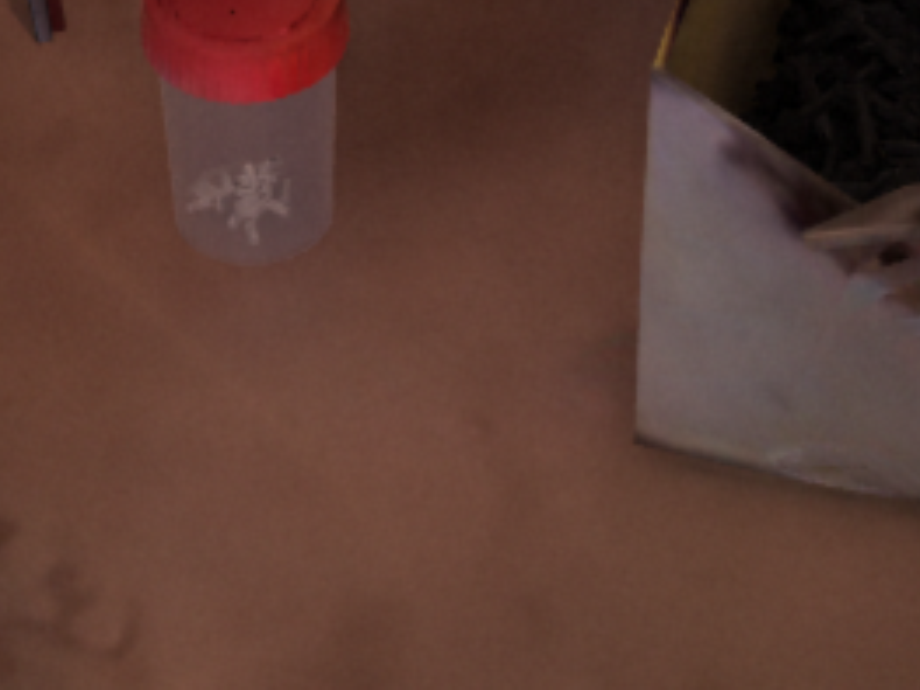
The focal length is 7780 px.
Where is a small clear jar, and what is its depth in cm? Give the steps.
Location: (285, 155)
Edges: (172, 174), (331, 164)
Span in the image = sqrt((331 - 172)^2 + (174 - 164)^2) = 159 px
Actual span ≈ 3.4 cm
Depth = focal length * actual span / span in the image = 7780 * 3.4 / 159 = 166.4 cm
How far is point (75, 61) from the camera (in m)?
1.71
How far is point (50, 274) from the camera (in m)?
1.66
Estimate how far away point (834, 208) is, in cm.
153.3
